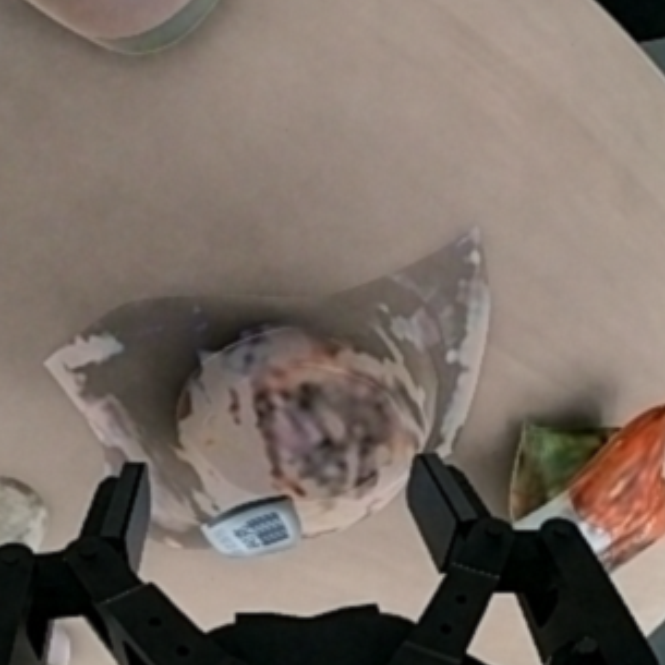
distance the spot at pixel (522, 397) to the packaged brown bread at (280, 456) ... 11.9 cm
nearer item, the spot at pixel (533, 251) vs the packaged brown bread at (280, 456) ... the packaged brown bread at (280, 456)
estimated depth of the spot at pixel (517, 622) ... 29.7 cm
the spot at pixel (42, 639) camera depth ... 9.2 cm
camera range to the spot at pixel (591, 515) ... 18.6 cm
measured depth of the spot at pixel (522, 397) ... 21.5 cm
